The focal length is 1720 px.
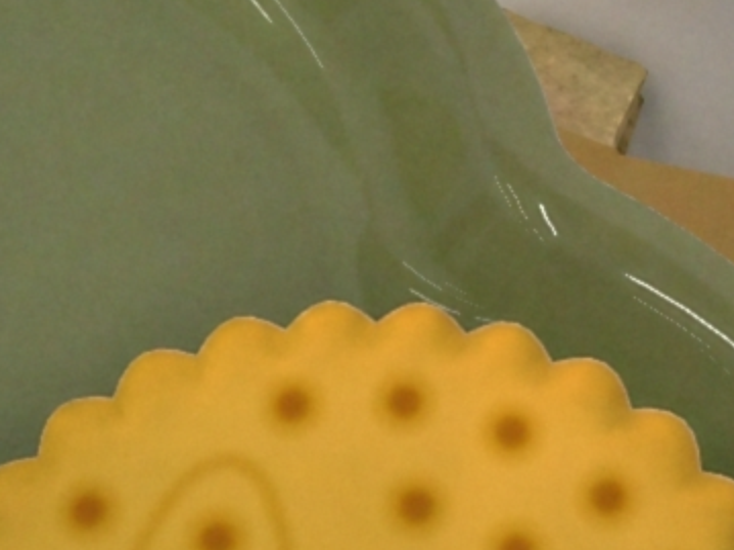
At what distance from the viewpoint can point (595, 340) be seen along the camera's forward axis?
0.502ft

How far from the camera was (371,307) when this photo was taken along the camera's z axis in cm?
16.1

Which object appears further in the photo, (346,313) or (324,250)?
(324,250)

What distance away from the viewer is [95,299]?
16.0cm

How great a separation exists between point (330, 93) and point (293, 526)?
0.09m

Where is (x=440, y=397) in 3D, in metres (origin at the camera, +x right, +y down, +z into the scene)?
(0.004, 0.006, 0.087)

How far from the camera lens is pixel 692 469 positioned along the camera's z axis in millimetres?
86

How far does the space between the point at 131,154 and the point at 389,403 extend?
0.09 metres

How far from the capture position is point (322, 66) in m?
0.18

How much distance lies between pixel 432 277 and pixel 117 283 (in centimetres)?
2.9

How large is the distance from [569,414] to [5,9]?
11.1 cm

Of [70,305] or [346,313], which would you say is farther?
[70,305]

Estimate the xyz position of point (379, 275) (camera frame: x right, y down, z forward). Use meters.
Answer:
(0.001, 0.000, 0.163)

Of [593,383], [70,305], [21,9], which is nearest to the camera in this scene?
[593,383]

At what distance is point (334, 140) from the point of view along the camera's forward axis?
172 millimetres

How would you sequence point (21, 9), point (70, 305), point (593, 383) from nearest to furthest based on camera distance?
point (593, 383) < point (70, 305) < point (21, 9)

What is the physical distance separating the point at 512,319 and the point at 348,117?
30 millimetres

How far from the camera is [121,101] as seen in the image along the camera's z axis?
0.17 meters

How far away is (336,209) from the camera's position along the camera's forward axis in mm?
168

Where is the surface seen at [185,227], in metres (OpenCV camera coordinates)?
(-0.017, -0.004, 0.165)

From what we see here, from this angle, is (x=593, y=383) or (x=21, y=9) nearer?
(x=593, y=383)

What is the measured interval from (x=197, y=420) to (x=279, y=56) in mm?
95

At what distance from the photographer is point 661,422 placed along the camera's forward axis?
86mm
